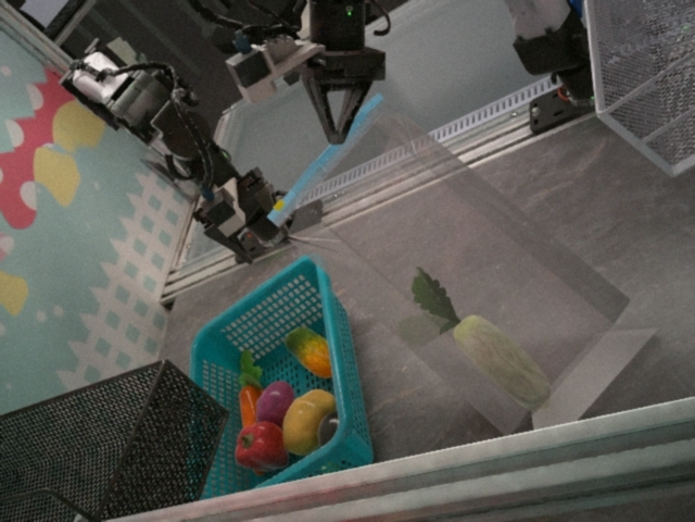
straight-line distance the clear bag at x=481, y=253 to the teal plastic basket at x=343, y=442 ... 0.27 meters.
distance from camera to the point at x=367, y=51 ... 0.81 meters.
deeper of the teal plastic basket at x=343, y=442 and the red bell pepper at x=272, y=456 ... The red bell pepper.
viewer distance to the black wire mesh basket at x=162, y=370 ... 0.67 meters.
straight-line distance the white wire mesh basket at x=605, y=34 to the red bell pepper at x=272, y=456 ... 0.70 meters.
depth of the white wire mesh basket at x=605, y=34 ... 0.60 meters.
